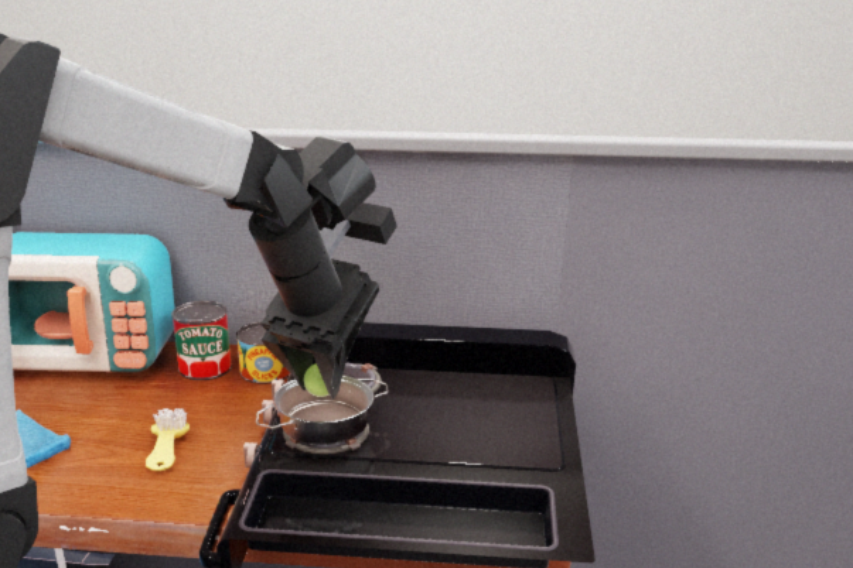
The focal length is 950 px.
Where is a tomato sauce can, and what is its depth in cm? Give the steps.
Location: (214, 351)
Edge pixels: (198, 301), (204, 379)
Span in pixels = sqrt((204 - 198)^2 + (379 - 301)^2) = 78 px
Actual span ≈ 10.3 cm
Distance = focal length * actual span / span in pixels = 950 * 10.3 / 78 = 125.4 cm
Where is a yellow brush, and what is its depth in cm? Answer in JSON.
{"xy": [169, 426], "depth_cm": 106.1}
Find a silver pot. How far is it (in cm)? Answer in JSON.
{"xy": [337, 423], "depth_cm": 92.0}
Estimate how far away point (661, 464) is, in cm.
130.1
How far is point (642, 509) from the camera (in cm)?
133.9
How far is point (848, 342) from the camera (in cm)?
119.0
